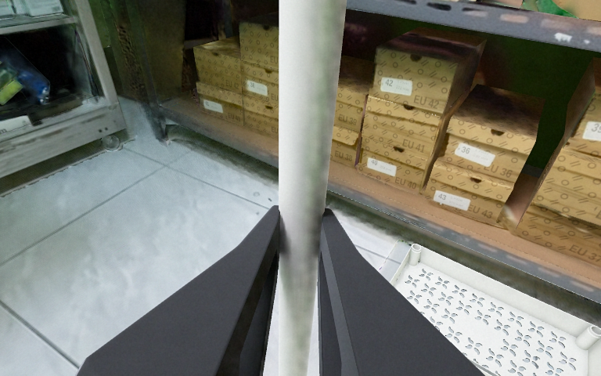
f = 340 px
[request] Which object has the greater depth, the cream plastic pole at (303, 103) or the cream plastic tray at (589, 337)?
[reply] the cream plastic tray
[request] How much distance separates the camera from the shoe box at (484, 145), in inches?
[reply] approximately 25.9 inches
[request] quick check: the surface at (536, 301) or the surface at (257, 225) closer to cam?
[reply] the surface at (257, 225)
